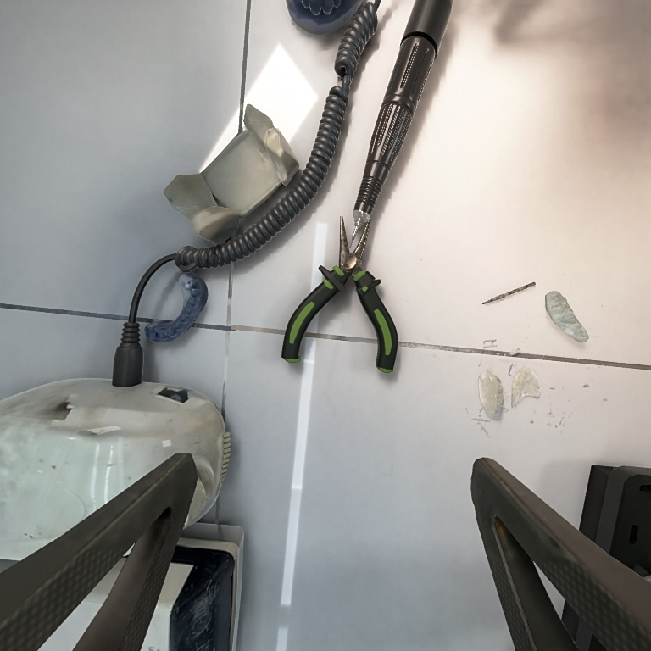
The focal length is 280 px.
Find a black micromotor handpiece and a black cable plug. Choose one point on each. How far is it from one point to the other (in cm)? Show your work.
Black micromotor handpiece: pixel (404, 106), depth ≈ 17.5 cm
Black cable plug: pixel (128, 367), depth ≈ 18.6 cm
Offset across the image ≈ 24.8 cm
Depth offset = 18.6 - 17.5 = 1.1 cm
Straight-line distance = sqrt(offset across the image^2 + depth offset^2) = sqrt(24.8^2 + 1.1^2) = 24.8 cm
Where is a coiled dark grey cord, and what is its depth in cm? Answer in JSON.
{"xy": [331, 118], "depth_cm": 18.3}
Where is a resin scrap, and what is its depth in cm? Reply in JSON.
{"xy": [525, 376], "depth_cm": 21.1}
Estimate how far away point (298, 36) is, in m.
0.191
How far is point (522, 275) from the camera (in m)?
0.206
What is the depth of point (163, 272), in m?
0.205
